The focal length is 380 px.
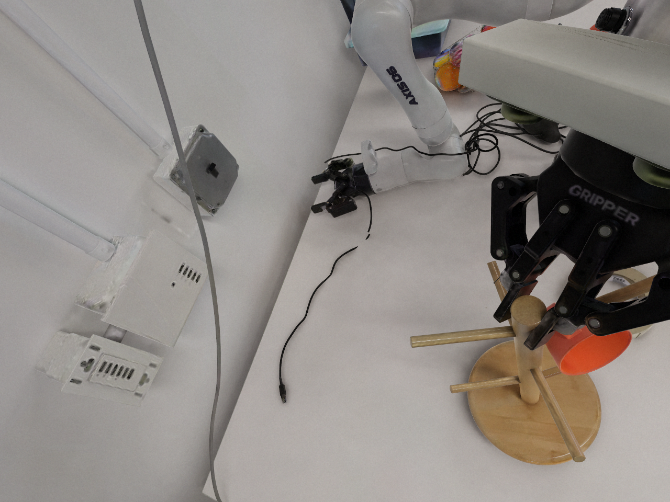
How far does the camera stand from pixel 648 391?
51.3 cm

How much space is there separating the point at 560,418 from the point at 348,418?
40.7 centimetres

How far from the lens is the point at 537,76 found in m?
0.15

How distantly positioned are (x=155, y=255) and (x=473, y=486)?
0.55 m

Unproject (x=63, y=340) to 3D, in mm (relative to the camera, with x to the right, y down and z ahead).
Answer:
(-341, 113, 478)

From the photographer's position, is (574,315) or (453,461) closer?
(574,315)

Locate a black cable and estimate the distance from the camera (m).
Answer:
(280, 387), 0.721 m

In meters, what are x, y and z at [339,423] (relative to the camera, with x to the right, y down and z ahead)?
(0.008, 0.298, 0.655)

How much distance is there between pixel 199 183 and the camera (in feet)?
1.91

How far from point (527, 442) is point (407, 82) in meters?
0.55

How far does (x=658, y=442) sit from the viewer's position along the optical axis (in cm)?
48.6

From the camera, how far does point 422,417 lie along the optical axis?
0.61 m

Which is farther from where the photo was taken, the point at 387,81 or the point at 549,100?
the point at 387,81

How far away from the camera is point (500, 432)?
1.702ft

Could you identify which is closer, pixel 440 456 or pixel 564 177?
pixel 564 177

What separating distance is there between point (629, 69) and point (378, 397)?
60.9cm

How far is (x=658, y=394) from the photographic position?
508mm

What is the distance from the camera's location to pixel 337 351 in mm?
721
